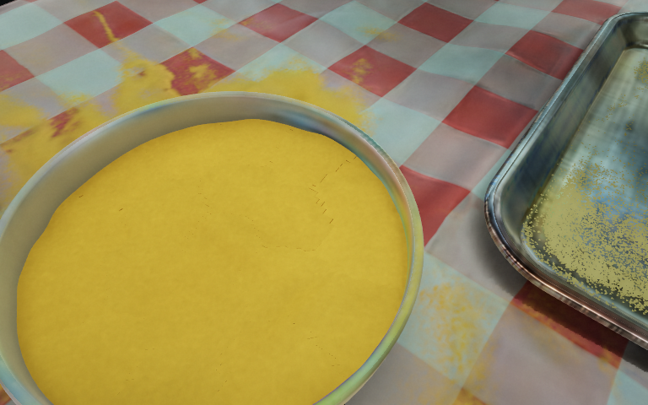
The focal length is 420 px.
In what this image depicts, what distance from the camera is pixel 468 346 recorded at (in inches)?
5.81

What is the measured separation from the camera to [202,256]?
0.122m

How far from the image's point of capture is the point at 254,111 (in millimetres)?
154

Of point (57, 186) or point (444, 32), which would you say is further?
point (444, 32)

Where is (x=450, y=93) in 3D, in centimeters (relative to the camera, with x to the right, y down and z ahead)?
(7.1, -6.2, 23.8)

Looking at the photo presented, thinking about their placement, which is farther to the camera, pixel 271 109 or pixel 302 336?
pixel 271 109

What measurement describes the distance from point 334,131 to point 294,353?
7.9 cm

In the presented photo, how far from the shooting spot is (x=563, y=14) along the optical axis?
11.81 inches

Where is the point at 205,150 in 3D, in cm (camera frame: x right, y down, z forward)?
(-4.1, -1.8, 14.8)

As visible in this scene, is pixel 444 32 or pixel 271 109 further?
pixel 444 32

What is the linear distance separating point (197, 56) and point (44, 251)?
0.174 m

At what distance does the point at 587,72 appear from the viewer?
239 mm

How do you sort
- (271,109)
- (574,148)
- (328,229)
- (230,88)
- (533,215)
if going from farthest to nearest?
(230,88) > (574,148) > (533,215) > (271,109) > (328,229)

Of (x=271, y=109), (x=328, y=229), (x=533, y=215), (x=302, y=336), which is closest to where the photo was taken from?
(x=302, y=336)

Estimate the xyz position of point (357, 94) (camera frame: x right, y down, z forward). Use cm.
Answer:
(1.9, -6.1, 24.1)

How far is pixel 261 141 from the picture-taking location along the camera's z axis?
5.89 inches

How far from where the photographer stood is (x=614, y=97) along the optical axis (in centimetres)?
24.3

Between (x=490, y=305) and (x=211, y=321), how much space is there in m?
0.104

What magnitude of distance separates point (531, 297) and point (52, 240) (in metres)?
0.166

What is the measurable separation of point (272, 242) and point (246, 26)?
0.679 feet

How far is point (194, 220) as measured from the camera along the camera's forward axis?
0.130m

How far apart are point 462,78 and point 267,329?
201 mm

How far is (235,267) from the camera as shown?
12.0 centimetres
